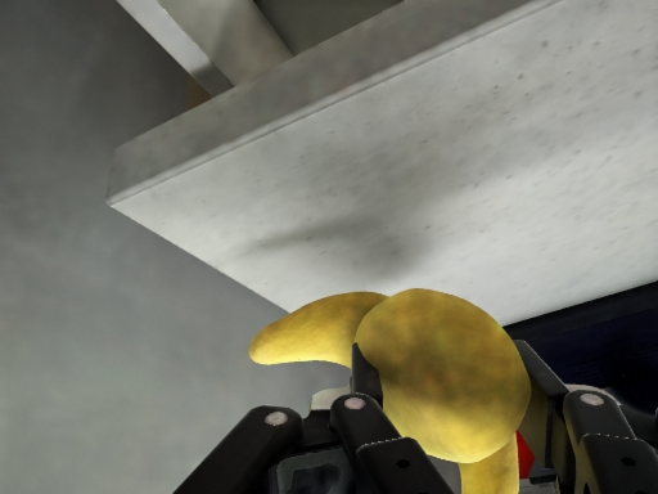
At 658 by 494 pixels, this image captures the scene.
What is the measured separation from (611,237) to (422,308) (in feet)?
0.616

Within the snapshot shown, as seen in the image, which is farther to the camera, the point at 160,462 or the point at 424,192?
the point at 160,462

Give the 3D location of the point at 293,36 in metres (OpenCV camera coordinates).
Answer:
(-0.023, -0.139, 0.333)

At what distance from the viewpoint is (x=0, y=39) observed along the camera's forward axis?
279mm

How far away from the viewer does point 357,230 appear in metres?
0.246

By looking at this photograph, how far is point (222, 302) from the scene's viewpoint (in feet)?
1.279

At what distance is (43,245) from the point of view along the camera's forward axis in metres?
0.262

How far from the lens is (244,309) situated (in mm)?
414

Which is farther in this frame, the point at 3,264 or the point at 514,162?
the point at 3,264

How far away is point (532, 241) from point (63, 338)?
25.0 centimetres

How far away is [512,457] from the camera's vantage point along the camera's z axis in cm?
16.7

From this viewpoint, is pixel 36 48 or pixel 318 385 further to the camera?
pixel 318 385

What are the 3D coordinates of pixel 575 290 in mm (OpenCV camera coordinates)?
(165, 29, 338)

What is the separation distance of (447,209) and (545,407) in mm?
123

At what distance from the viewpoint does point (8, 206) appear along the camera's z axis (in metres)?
0.252

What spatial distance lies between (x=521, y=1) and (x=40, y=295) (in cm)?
24.6

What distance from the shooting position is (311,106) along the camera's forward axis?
17.4 centimetres
